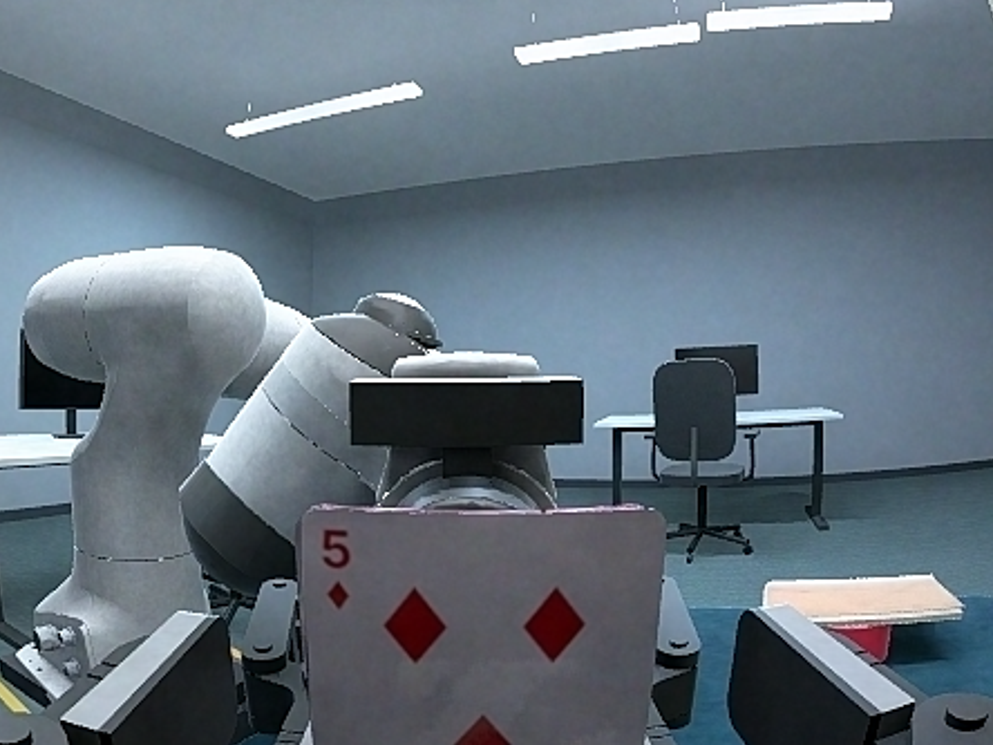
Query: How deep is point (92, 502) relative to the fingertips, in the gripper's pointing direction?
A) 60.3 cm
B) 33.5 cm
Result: B
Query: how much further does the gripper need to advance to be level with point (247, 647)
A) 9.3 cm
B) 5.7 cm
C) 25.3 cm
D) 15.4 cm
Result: B
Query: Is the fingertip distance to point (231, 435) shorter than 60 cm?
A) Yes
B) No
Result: A
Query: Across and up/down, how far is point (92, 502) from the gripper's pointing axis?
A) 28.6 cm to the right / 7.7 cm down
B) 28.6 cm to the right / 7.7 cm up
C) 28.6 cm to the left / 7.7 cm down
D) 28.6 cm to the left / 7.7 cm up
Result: C
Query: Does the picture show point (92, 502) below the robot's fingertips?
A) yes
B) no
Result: B
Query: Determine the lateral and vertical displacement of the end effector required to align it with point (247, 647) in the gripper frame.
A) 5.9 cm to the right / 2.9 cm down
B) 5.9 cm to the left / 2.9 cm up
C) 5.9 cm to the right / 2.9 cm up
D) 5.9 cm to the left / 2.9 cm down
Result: D
